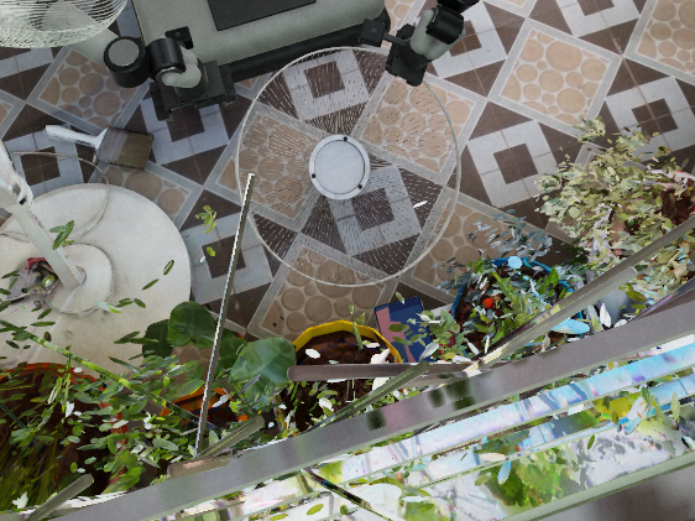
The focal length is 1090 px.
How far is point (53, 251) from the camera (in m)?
1.83
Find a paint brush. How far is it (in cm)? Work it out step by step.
Location: (137, 144)
Edge pixels: (48, 134), (149, 152)
Size in pixels = √((149 − 48)² + (152 − 134)²) = 103 px
Real size ≈ 21.4 cm
Depth = focal length × real size ÷ size in pixels = 1090 × 21.4 ÷ 103 = 226.5 cm
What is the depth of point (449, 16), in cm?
188.0
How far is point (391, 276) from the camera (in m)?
2.00
